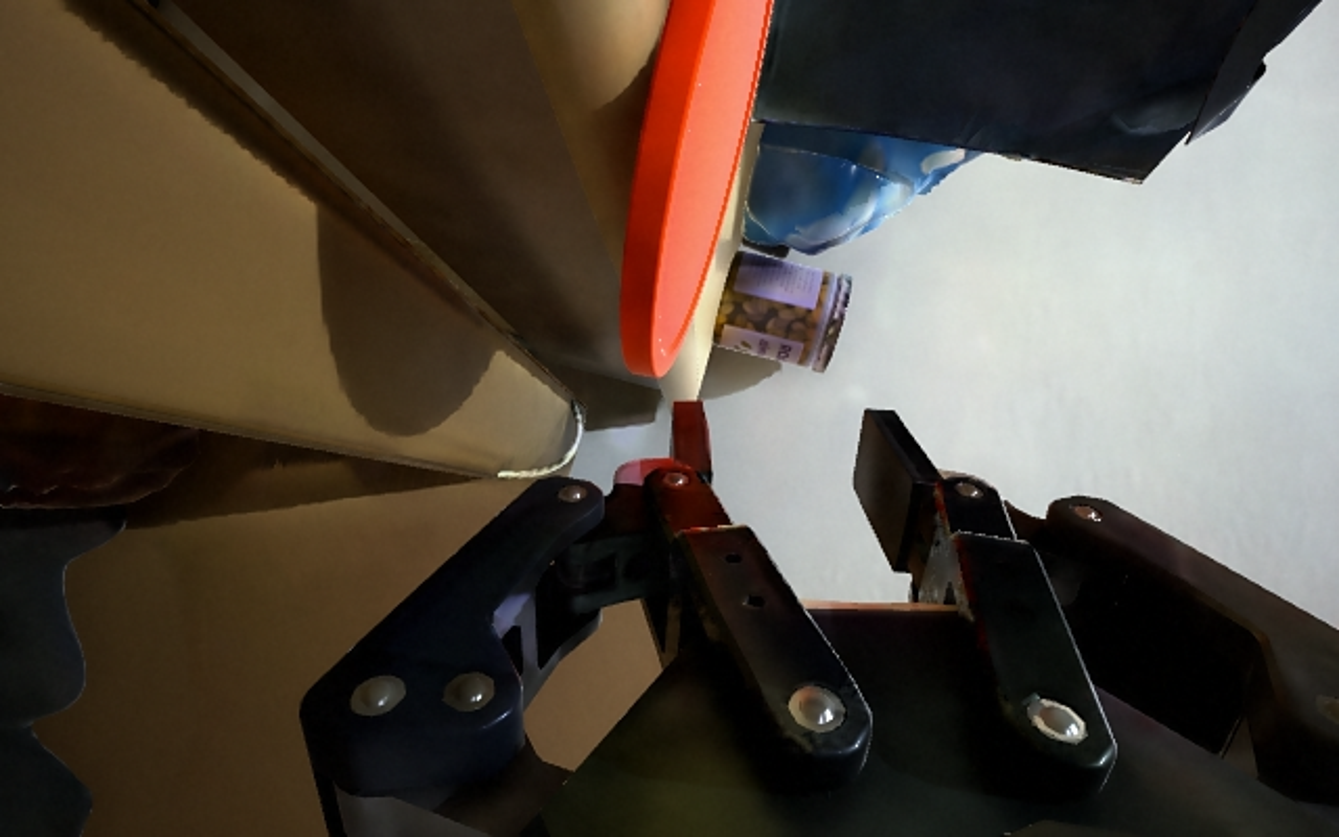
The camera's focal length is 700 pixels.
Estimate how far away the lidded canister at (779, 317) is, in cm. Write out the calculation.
Real size ≈ 8.2 cm
Edge pixels: (769, 359), (793, 263)
Size in pixels = √((793 − 769)² + (359 − 263)²) = 99 px
Distance = focal length × real size / size in pixels = 700 × 8.2 / 99 = 58.0 cm
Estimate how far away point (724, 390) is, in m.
0.67
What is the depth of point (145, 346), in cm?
14.3
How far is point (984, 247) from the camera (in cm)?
66.9
